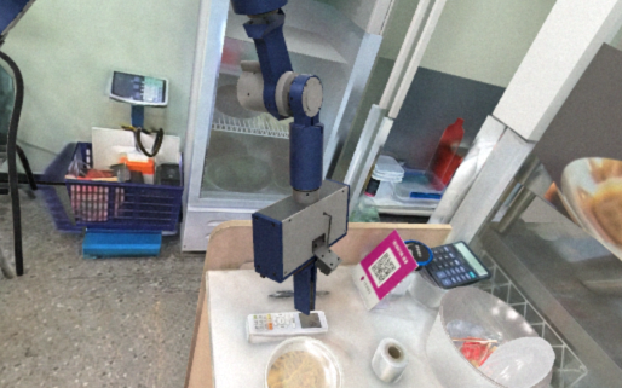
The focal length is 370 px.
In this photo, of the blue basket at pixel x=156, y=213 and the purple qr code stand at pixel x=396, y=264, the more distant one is the blue basket.
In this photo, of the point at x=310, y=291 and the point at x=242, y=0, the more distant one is the point at x=310, y=291.
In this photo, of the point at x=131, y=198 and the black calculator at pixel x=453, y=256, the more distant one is the point at x=131, y=198.
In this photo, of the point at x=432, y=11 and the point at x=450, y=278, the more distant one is the point at x=432, y=11.
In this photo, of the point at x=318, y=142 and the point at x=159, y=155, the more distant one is the point at x=159, y=155.
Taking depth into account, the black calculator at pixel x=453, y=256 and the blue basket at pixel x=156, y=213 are 1362mm apart.
